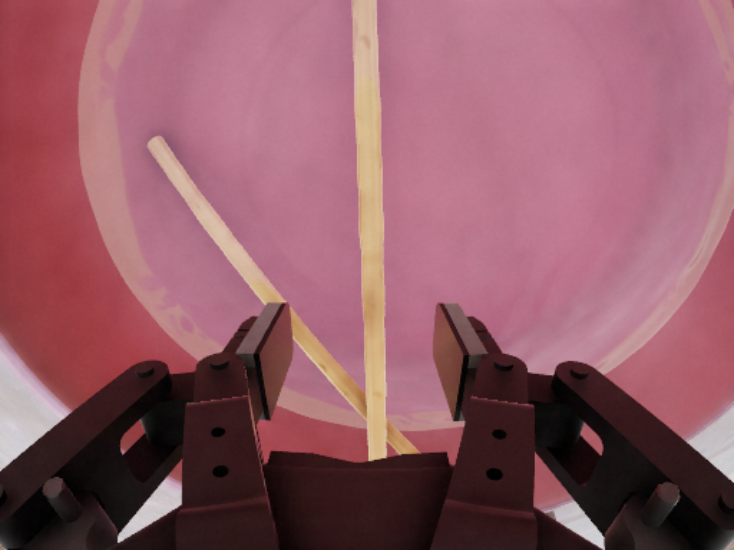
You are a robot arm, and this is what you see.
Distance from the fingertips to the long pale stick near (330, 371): 0.09 m.
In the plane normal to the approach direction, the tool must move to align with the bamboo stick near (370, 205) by 0.00 m right and 0.04 m up.
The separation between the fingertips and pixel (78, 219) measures 0.16 m.
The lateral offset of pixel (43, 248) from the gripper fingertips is 0.16 m left.
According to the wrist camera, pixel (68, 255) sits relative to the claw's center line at 0.02 m up.
